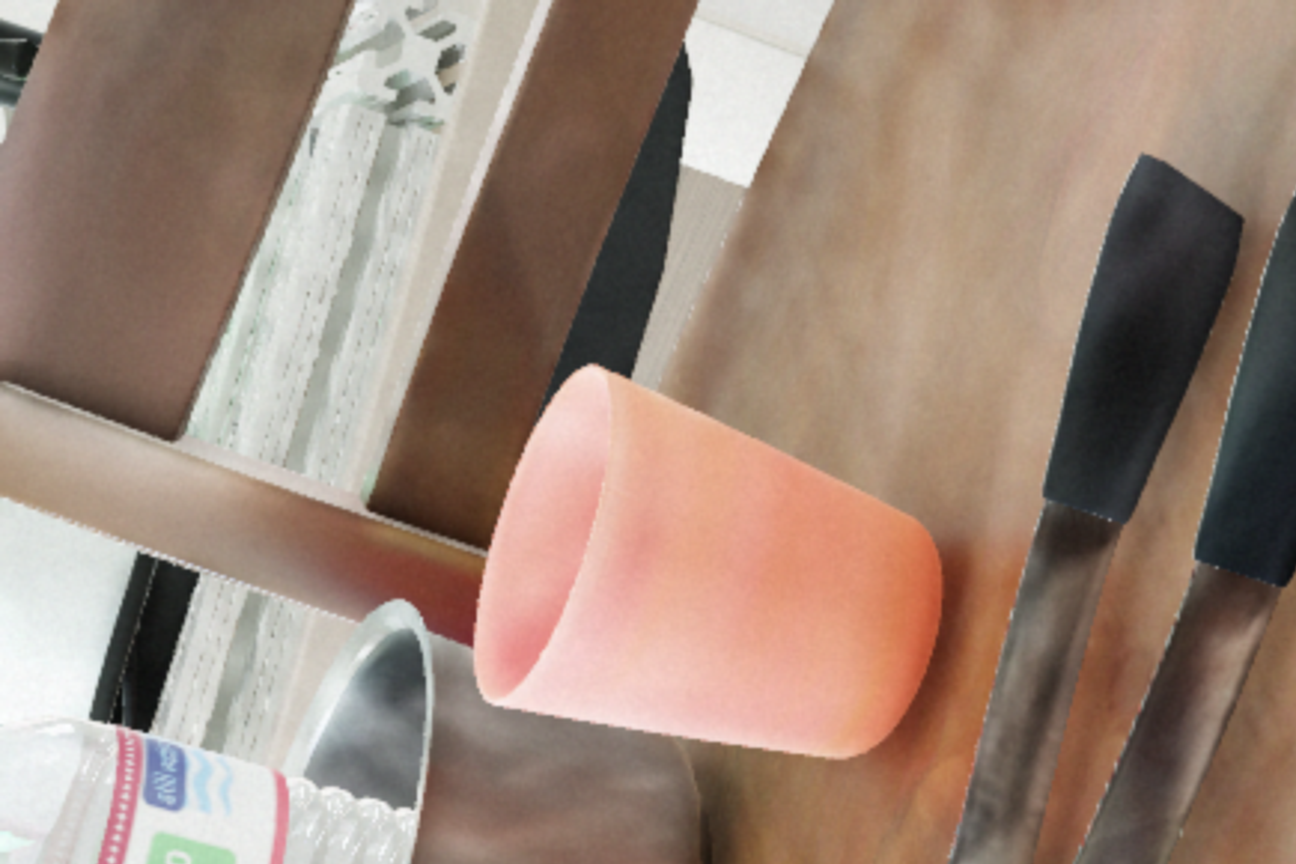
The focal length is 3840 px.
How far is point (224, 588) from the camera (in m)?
1.338
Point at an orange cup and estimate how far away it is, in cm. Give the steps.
Pixel: (686, 543)
Opposite edges: (666, 732), (762, 444)
Apparent size = √((762 − 666)² + (732 − 444)²) = 304 px
Real size ≈ 6.5 cm
Depth = focal length × real size / apparent size = 3840 × 6.5 / 304 = 82.1 cm
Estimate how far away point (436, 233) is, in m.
1.353
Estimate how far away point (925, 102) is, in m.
0.944
